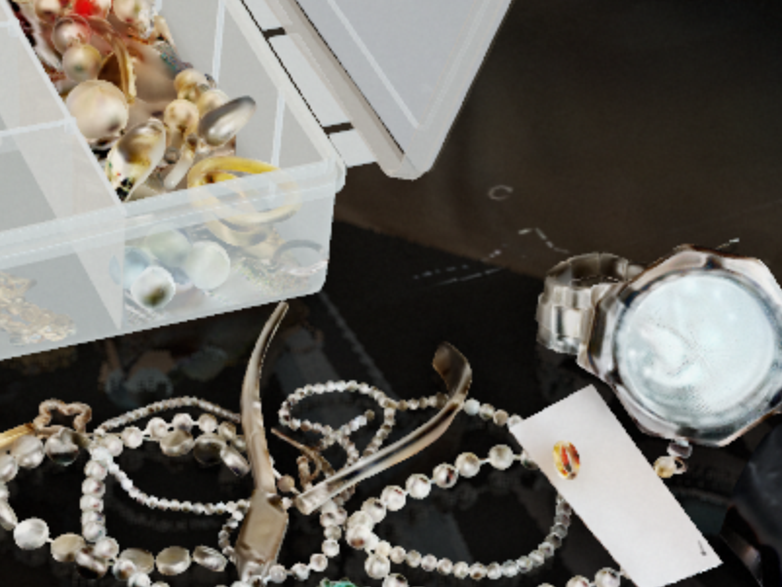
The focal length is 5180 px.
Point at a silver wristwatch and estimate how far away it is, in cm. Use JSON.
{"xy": [704, 353], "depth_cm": 131.6}
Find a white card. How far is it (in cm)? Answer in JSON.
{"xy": [654, 543], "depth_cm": 128.9}
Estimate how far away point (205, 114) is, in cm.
136.8
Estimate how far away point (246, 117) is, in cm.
137.1
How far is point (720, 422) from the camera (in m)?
1.319
